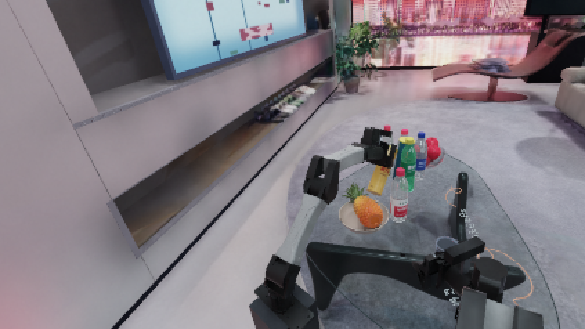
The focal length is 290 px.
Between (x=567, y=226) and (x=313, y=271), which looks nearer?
(x=313, y=271)

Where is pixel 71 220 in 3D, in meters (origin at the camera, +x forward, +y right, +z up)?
(1.128, -0.753, -0.191)

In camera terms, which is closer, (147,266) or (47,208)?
(47,208)

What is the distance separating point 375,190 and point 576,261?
1010mm

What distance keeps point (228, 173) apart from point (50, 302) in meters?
1.012

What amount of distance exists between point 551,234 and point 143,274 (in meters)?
2.000

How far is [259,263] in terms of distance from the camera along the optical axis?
1.511 metres

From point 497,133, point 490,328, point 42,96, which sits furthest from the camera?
point 497,133

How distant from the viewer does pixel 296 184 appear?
6.824ft

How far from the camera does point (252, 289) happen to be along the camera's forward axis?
54.41 inches

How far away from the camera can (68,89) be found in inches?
42.22

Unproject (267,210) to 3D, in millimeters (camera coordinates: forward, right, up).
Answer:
(1876, -127, -288)

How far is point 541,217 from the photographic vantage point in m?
1.419

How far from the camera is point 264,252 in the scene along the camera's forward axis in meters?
1.570

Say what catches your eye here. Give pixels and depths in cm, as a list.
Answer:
- red capped water bottle (397, 212): 102.8 cm
- pineapple (363, 203): 104.2 cm

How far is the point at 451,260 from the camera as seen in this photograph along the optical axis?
567 mm

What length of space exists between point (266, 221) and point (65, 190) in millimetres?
962

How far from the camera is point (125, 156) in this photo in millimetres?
1282
